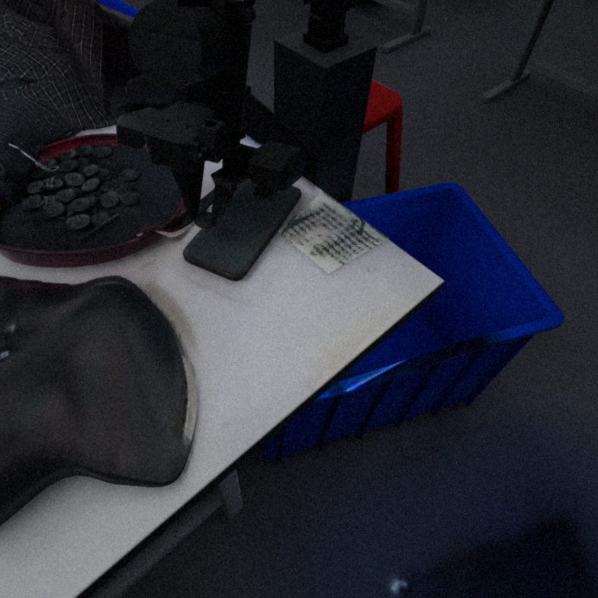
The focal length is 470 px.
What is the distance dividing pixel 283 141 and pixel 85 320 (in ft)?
1.83

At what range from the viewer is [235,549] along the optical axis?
103.5cm

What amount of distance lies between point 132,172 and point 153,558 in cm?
69.1

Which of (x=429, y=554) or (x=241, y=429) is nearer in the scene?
(x=241, y=429)

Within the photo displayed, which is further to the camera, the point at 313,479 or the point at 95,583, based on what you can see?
the point at 313,479

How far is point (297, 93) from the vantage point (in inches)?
35.25

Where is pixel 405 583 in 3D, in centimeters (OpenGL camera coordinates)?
(21.9, -58.0, -101.4)

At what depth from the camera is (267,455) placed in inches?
43.23

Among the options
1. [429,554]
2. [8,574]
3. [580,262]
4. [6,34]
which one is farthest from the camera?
[580,262]

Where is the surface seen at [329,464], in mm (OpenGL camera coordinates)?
(73, -387, -1144)

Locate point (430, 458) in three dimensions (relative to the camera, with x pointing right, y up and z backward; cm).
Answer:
(31.7, -37.9, -116.2)

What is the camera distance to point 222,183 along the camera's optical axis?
0.45 metres

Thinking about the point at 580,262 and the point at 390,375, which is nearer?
the point at 390,375

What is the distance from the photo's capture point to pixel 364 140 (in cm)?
189.6

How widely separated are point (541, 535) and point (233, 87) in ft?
3.74

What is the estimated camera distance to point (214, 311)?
0.49m

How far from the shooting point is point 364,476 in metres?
1.13

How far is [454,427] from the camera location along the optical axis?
120.8 centimetres

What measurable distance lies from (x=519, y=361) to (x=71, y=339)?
4.037 feet

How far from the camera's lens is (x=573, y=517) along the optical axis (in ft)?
3.61

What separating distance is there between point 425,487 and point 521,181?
124.5cm

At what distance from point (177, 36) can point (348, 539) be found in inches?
40.77

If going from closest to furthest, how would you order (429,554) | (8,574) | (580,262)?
(8,574) → (429,554) → (580,262)
